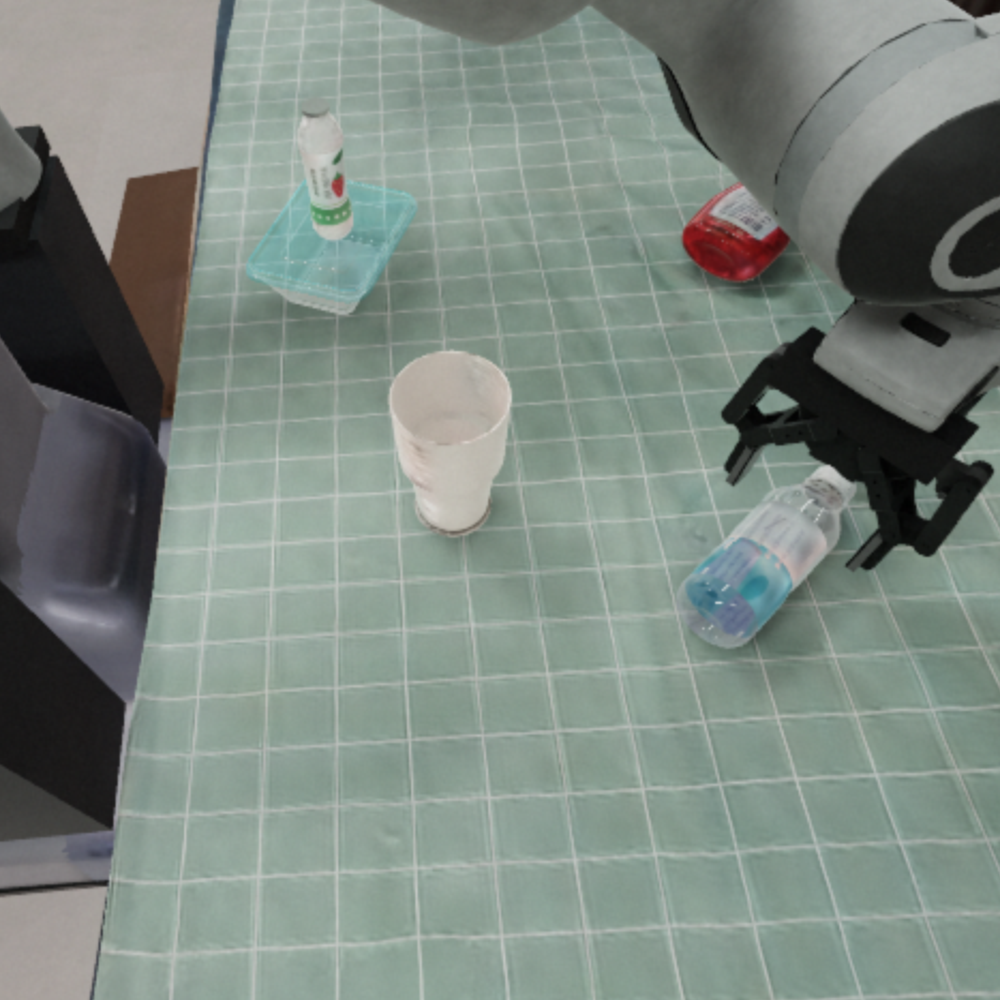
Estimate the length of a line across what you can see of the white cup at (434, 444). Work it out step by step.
True size ≈ 7.1 cm
Endpoints: (396, 444), (504, 444)
Size in the image = 504 - 396 = 108 px
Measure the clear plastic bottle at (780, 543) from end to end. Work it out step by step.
True size ≈ 14.1 cm
Endpoints: (695, 631), (834, 488)
Size in the image = √((834 - 695)² + (631 - 488)²) = 199 px
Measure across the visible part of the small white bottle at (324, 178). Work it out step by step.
True size ≈ 11.6 cm
Endpoints: (314, 98), (333, 239)
Size in the image = √((333 - 314)² + (239 - 98)²) = 142 px
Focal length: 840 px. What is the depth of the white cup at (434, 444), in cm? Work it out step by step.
Distance from the camera = focal length · true size / size in the image = 840 · 7.1 / 108 = 55.2 cm
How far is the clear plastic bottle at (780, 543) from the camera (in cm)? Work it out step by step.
Distance from the camera = focal length · true size / size in the image = 840 · 14.1 / 199 = 59.5 cm
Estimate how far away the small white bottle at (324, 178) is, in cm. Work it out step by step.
Distance from the camera = focal length · true size / size in the image = 840 · 11.6 / 142 = 68.6 cm
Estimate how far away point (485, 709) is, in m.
0.56
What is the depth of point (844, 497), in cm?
58.5
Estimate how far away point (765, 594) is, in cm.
53.7
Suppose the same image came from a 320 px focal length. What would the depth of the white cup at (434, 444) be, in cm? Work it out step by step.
Distance from the camera = focal length · true size / size in the image = 320 · 7.1 / 108 = 21.0 cm
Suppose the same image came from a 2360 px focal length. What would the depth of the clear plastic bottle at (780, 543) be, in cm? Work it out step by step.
Distance from the camera = focal length · true size / size in the image = 2360 · 14.1 / 199 = 167.2 cm
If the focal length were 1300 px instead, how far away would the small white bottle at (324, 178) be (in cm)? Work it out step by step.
Distance from the camera = focal length · true size / size in the image = 1300 · 11.6 / 142 = 106.2 cm
